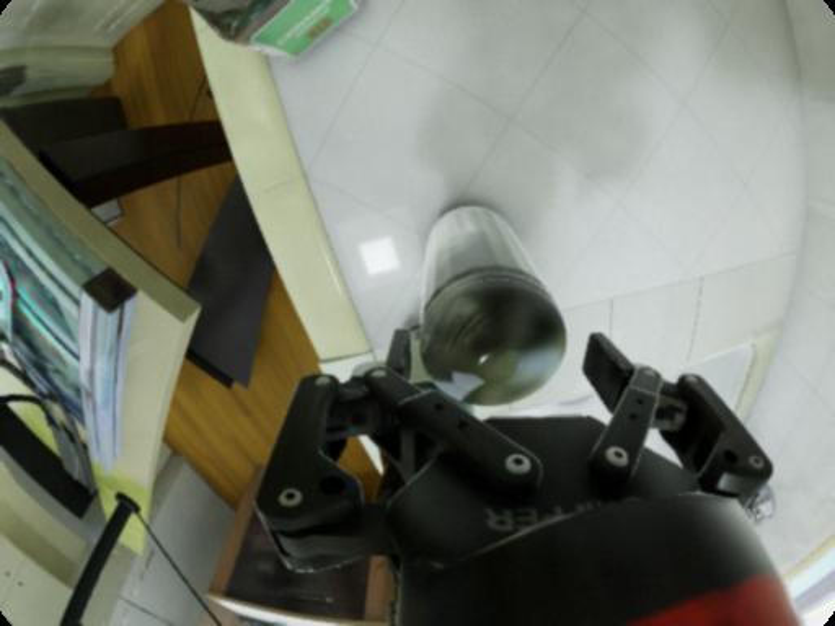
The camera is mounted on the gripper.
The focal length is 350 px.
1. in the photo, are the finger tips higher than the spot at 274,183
No.
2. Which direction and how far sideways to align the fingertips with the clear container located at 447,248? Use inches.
My estimate is 1.0 in to the left.
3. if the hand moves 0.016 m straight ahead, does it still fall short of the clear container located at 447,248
Yes.
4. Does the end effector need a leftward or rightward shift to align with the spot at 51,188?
Left!
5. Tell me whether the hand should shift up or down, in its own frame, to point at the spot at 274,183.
Move up.
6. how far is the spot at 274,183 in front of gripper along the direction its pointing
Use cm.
Roughly 10.4 cm.
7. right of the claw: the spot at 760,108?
Yes.
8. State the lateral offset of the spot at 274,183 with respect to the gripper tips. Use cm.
Approximately 15.4 cm to the left.
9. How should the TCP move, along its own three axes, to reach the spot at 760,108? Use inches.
It's 10.9 in to the right, 7.3 in up and 3.6 in forward in the gripper's frame.
